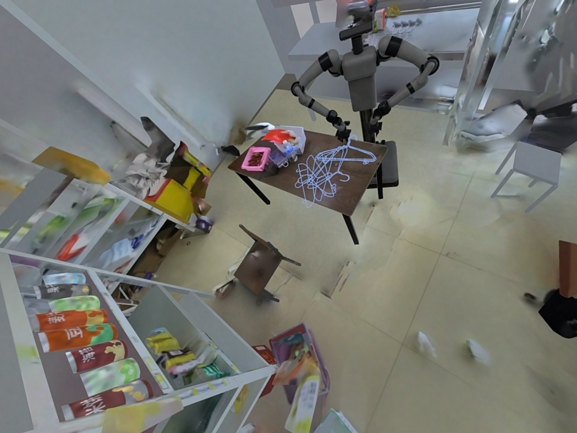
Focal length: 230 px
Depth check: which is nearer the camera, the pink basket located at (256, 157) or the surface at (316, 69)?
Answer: the surface at (316, 69)
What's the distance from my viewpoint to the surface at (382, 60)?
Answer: around 1.38 metres
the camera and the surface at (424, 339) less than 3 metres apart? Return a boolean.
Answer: true
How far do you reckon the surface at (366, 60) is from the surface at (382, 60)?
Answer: around 0.10 metres
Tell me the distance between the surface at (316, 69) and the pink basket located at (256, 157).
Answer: around 0.90 metres
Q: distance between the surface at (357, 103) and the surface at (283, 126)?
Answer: around 0.65 metres
